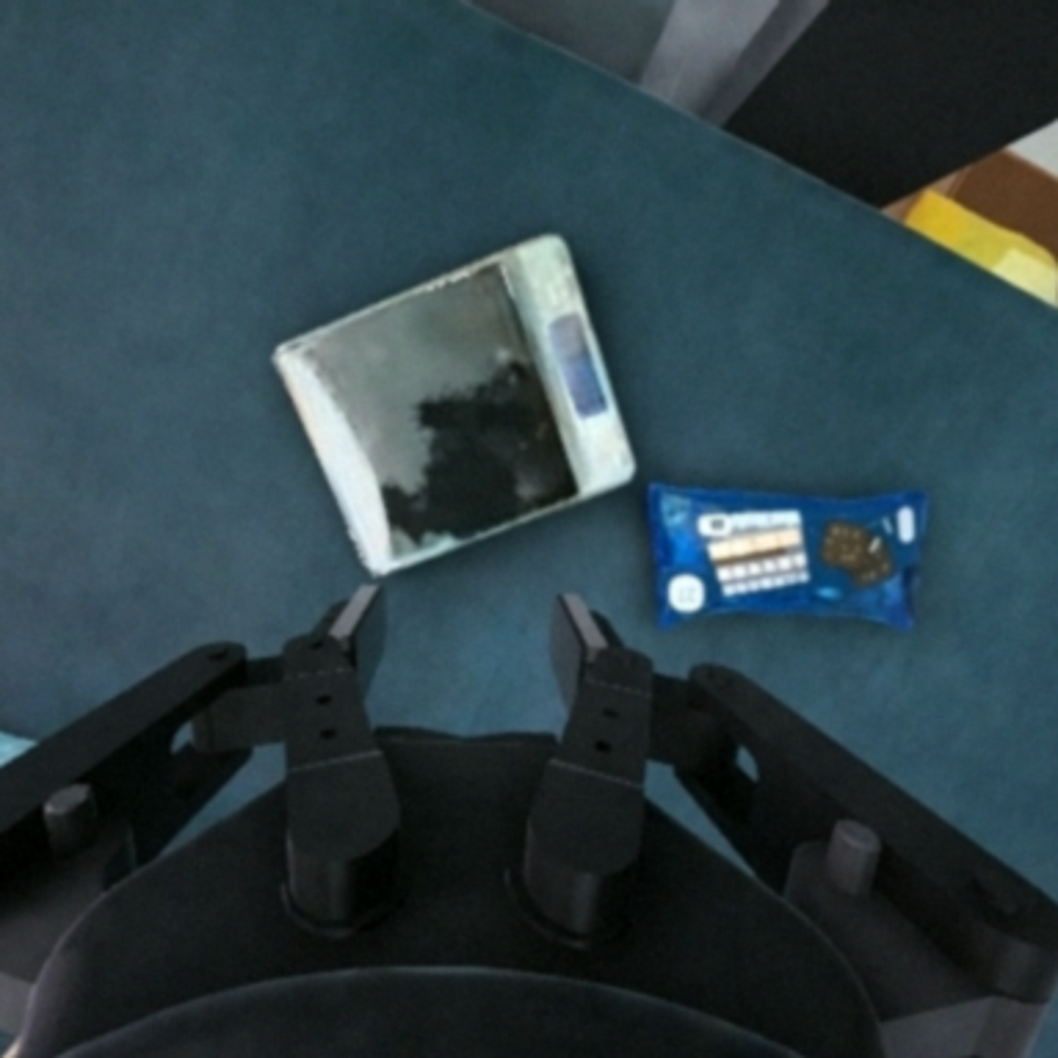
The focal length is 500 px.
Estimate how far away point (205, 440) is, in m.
0.223
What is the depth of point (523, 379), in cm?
19.9
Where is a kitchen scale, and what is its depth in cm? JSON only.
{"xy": [459, 437], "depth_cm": 20.4}
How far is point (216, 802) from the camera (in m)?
0.264
